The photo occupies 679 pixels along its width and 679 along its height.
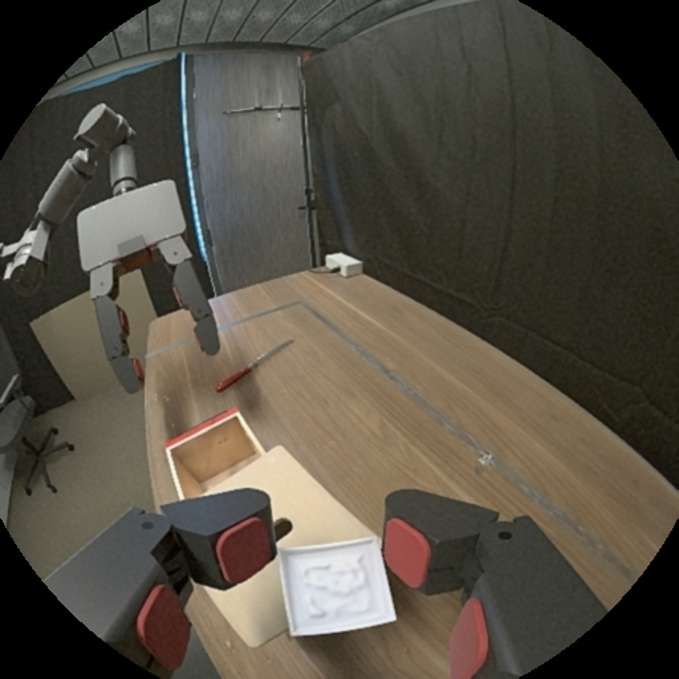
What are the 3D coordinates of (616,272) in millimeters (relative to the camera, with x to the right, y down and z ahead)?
(481, -116, 266)

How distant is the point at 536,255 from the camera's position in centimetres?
39.4

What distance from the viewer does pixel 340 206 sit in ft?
2.79

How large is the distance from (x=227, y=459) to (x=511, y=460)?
42.8 centimetres

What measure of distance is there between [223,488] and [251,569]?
0.15m

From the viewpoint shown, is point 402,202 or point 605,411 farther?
point 402,202

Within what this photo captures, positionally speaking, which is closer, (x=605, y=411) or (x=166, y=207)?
(x=166, y=207)

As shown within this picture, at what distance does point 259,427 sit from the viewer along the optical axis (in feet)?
1.32

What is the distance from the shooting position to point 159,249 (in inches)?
12.17

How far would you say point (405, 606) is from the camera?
0.18 metres

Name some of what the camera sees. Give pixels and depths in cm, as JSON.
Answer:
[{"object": "knife", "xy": [268, 354], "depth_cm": 55.1}]

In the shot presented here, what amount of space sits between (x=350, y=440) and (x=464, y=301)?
0.43 m

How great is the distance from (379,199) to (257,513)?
2.542 ft

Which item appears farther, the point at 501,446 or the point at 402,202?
the point at 402,202

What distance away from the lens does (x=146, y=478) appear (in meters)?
1.06

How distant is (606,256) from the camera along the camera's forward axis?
10.78 inches

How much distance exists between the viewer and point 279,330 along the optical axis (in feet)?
2.07

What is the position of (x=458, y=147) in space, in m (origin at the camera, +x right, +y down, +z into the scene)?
(0.267, -0.430, 0.442)
